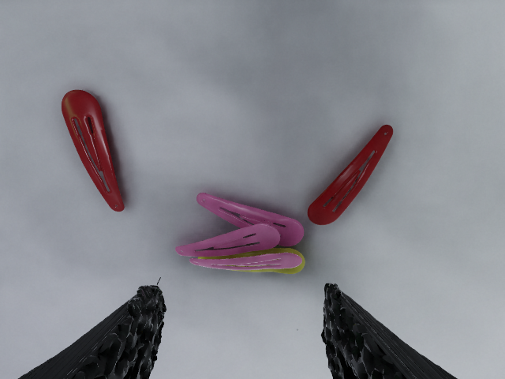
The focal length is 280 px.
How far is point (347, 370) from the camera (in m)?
0.075
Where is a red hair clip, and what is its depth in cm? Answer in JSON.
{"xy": [326, 219], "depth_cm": 10.8}
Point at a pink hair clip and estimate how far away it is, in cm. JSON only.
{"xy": [223, 264], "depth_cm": 10.7}
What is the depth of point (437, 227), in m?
0.115
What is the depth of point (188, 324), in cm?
13.6
